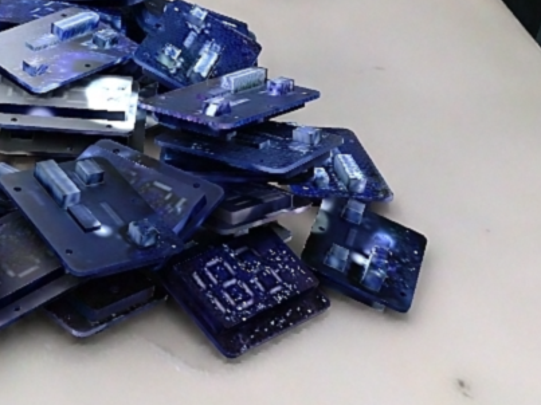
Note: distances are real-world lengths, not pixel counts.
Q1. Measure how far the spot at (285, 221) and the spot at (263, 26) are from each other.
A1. approximately 6 in

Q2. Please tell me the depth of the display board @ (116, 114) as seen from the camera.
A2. approximately 18 in

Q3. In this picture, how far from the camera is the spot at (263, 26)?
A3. approximately 23 in

